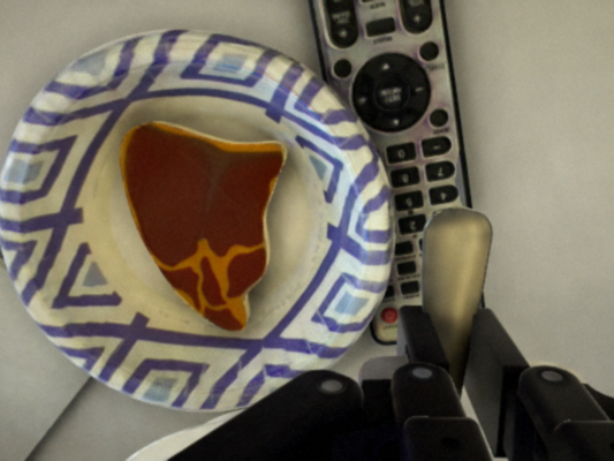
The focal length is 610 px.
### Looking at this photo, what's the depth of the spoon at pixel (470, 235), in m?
0.149m.

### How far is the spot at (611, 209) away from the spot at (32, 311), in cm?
24.6cm.

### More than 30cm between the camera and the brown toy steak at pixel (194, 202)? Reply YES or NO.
NO.

